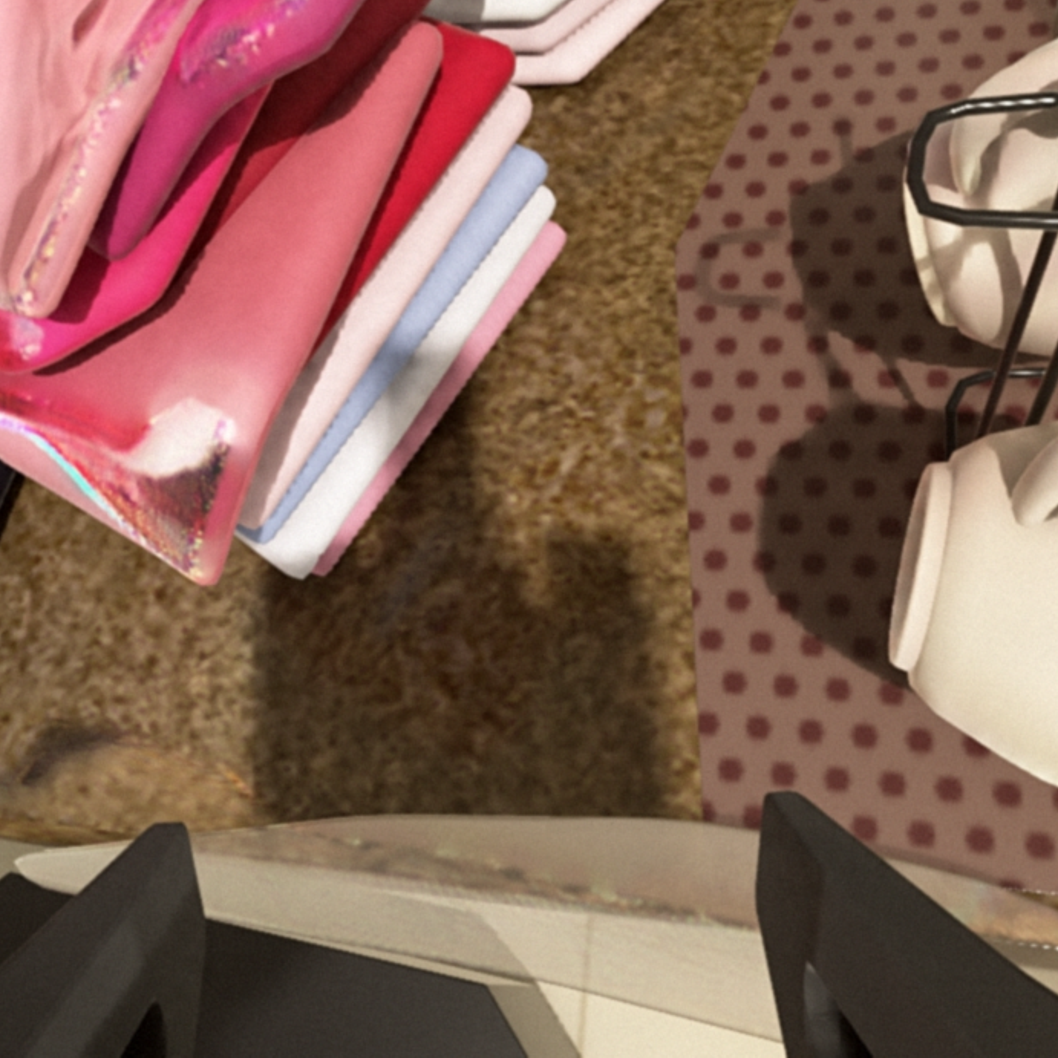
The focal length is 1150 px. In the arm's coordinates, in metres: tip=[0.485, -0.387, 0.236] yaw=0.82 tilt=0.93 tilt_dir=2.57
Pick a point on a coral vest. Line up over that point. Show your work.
Coral vest: pixel (22, 77)
Going straight down, the gripper lands at: (681, 946)
Gap right in the image ≈ -0.106 m
Gap up in the image ≈ 0.174 m
Image right, in the arm's axes = (cos(yaw), sin(yaw)) = (cos(0.82), sin(0.82)) = (0.682, 0.731)
Image up, in the arm's axes = (-sin(yaw), cos(yaw)) = (-0.731, 0.682)
Move = gap right × image right + gap up × image up = -0.106 × (0.682, 0.731) + 0.174 × (-0.731, 0.682) = (-0.199, 0.041) m
Target = tip + move = (0.485, -0.387) + (-0.199, 0.041) = (0.286, -0.346) m
Length of the move = √((-0.199)² + 0.041²) = 0.203 m
Lined up to begin with (within 0.02 m)? 0.203 ≥ 0.02, so no
